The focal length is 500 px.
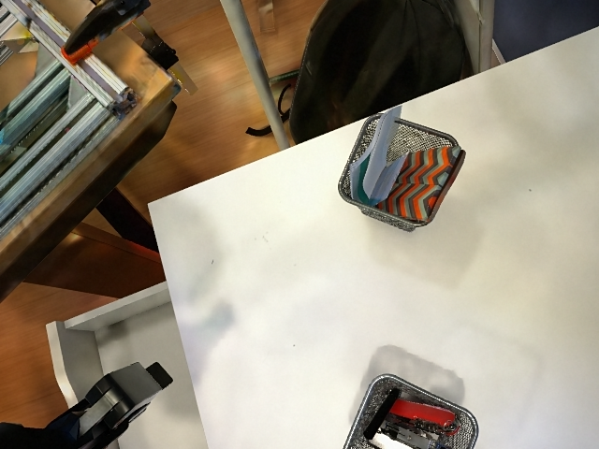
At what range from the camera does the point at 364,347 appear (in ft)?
1.84

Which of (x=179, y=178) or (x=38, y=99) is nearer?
(x=38, y=99)

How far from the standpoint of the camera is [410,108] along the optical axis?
0.62 meters

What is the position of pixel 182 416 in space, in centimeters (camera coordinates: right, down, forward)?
(-16.9, 27.6, 72.4)

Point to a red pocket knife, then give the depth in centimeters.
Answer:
(410, 413), 49.3 centimeters

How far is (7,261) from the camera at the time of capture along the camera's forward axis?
2.144 feet

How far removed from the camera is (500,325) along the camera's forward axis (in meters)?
0.54

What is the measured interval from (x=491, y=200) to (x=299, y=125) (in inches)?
32.62

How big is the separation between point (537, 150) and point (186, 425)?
1.931 feet

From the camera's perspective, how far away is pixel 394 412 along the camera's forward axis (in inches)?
20.17

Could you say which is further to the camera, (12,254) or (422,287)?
(12,254)

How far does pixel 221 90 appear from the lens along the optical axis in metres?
1.53

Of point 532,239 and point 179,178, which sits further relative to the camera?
point 179,178

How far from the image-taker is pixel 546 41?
1.05 m

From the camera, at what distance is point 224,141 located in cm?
148.5

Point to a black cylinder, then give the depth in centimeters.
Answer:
(396,394), 52.6 centimeters

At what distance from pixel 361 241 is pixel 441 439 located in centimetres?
22.6

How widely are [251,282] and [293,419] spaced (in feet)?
0.53

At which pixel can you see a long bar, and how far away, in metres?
(241, 31), 0.623 metres

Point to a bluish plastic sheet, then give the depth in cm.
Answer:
(385, 191), 50.4 cm

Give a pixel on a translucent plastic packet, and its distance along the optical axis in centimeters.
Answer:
[360, 182], 51.2 centimeters

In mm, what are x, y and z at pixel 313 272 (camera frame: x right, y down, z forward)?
(16, 57, 591)
